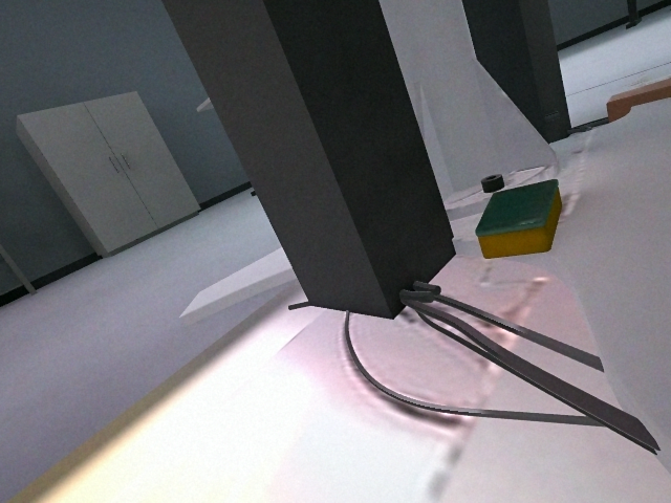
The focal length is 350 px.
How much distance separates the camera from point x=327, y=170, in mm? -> 303 mm
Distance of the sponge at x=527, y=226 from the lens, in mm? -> 304 mm
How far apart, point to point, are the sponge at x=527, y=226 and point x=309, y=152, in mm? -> 202 mm
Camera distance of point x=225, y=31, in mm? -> 304 mm
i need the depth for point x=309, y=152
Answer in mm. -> 307 mm
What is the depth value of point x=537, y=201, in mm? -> 335 mm
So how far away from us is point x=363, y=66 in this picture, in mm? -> 326 mm
